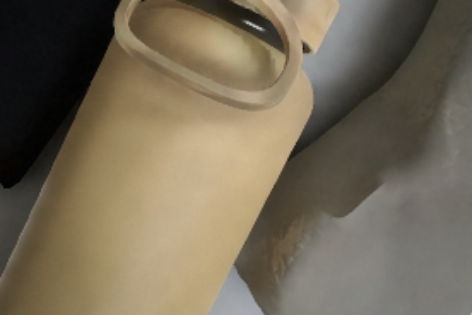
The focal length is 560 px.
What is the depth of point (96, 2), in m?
0.247
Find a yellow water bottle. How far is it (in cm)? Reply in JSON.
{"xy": [144, 192], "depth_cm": 20.5}
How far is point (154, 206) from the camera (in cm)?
20.6
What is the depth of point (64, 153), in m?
0.230
